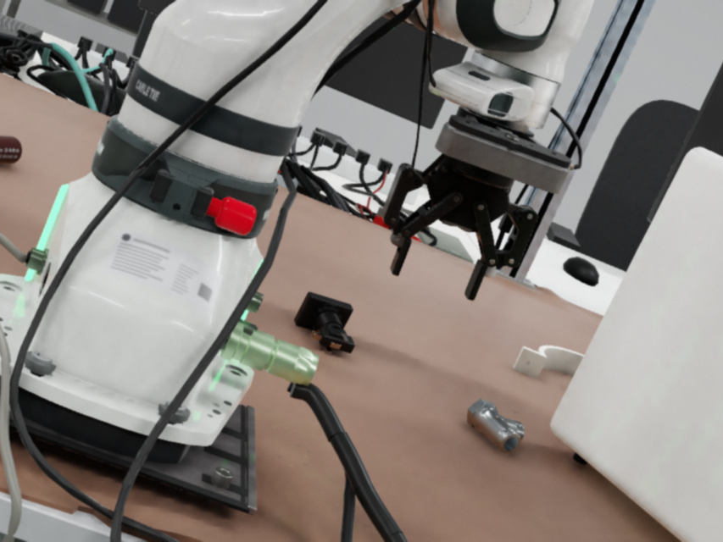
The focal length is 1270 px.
Which is closer to where the photo was taken from, the metal tee fitting @ x=496, y=423 or the spot at pixel x=106, y=467?
the spot at pixel x=106, y=467
How much extra distance from the camera does the spot at pixel x=582, y=284 have compared with the black push switch @ x=334, y=318?
1.13 m
Say the depth of the white pipe clamp @ x=556, y=362.
1.46 m
Can you tell how far the spot at pixel x=203, y=222 is from the camera?
0.78 m
